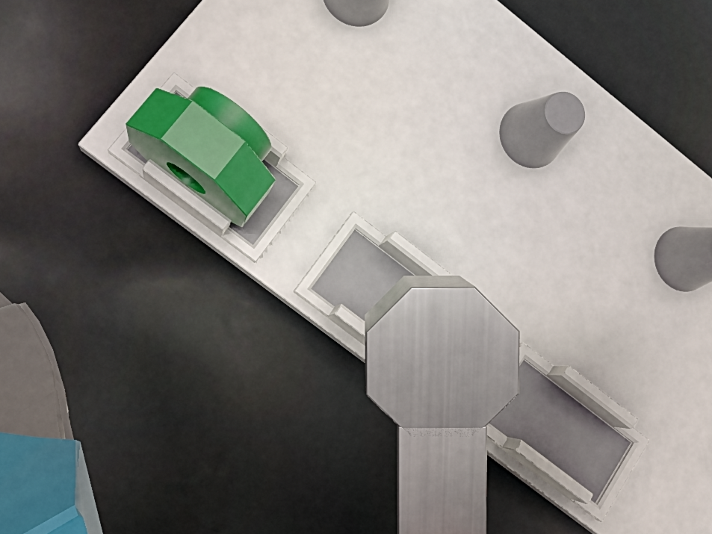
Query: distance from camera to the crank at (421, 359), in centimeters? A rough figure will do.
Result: 13
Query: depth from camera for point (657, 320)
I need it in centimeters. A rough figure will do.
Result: 29
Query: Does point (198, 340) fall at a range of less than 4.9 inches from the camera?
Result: No
